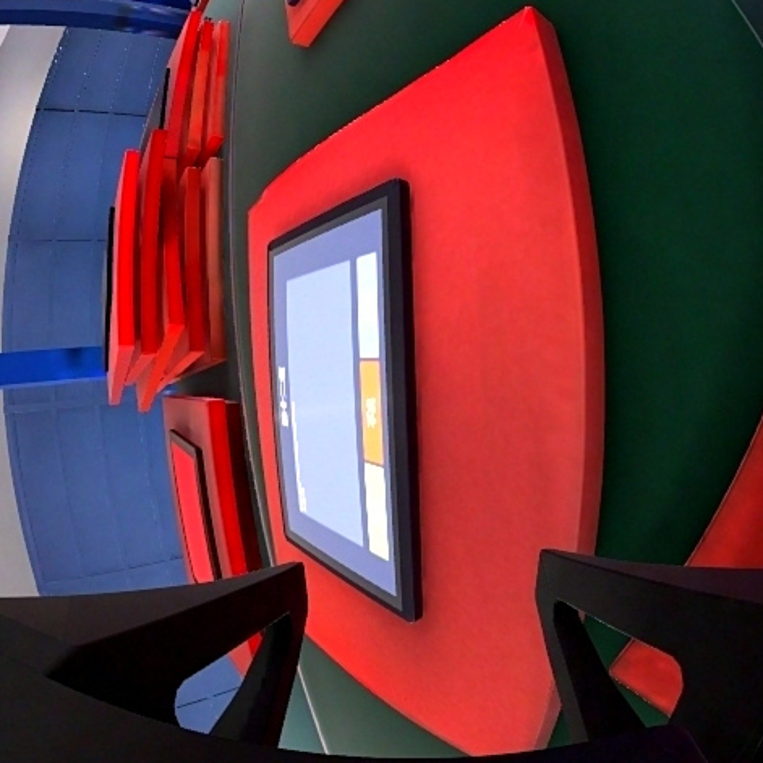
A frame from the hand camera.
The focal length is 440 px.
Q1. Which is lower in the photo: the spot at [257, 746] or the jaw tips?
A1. the spot at [257, 746]

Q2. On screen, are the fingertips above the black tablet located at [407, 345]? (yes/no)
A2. no

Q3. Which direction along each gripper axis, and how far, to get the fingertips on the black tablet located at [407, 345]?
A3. left 0.5 cm, up 5.3 cm, forward 12.4 cm

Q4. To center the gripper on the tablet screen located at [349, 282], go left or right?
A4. left

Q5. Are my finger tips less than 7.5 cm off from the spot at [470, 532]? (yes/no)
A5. no

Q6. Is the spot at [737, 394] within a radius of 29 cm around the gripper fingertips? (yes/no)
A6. yes

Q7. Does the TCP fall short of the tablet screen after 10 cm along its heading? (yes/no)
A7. yes

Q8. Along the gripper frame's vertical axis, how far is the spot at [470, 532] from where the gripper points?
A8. down 3.5 cm

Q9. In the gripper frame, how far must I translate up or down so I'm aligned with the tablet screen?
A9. up 8.8 cm

